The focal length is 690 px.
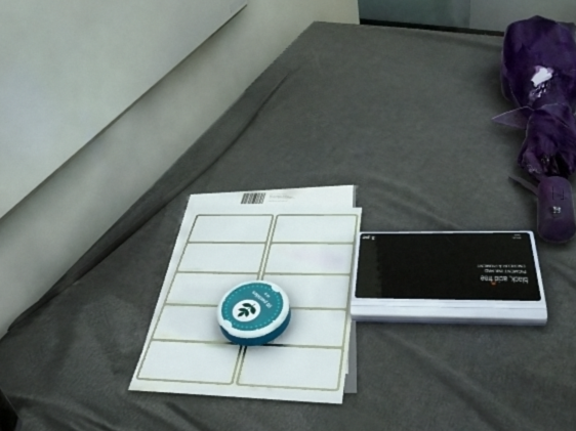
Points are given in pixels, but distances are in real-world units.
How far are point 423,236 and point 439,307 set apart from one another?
104mm

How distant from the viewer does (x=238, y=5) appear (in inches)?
41.25

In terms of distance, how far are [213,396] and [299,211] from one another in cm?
27.6

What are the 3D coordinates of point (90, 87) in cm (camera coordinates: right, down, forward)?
(-23.6, -15.4, 81.5)

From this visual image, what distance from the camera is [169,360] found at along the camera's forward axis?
72.0cm

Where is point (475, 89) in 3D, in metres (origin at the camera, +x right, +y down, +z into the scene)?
(0.278, -0.188, 1.028)

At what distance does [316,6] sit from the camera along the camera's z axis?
1.28 m

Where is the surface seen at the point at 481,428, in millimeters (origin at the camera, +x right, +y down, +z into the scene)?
(171, 188, 621)

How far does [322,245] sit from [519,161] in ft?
0.89

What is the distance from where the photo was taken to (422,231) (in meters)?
0.79

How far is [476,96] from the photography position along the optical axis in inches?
39.90

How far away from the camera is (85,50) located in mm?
795

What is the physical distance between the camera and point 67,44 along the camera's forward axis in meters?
0.77

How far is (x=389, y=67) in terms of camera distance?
111.2 cm

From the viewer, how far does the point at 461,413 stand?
2.082 ft

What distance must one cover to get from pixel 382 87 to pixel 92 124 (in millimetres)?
461
